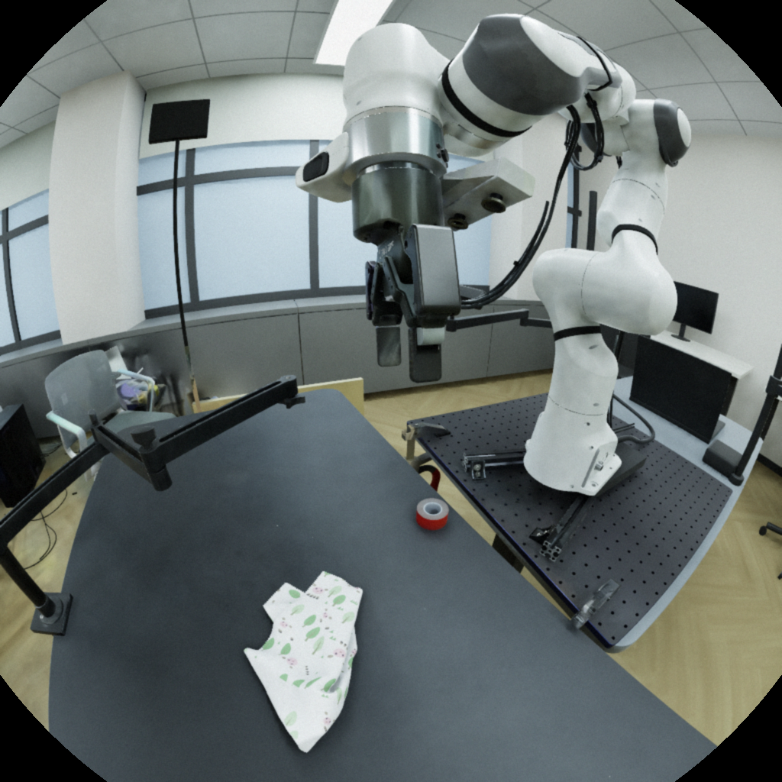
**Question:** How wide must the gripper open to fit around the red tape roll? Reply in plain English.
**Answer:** I'd say 5.0 cm.

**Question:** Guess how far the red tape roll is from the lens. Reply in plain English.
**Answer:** About 49.0 cm from the camera.

